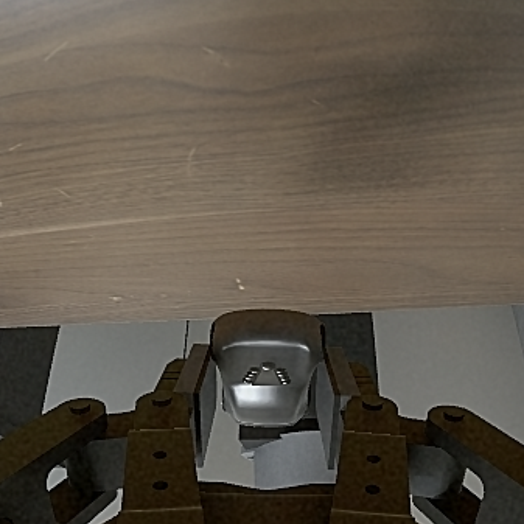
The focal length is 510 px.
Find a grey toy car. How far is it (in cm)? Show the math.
Position in the image: (283, 358)
Edges: (217, 367), (315, 367)
Size in pixels = 315 - 217 = 98 px
Actual size ~ 2.9 cm
Depth = focal length * actual size / size in pixels = 510 * 2.9 / 98 = 15.1 cm
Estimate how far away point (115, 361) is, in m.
1.251
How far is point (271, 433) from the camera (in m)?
0.540
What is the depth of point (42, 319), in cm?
35.3
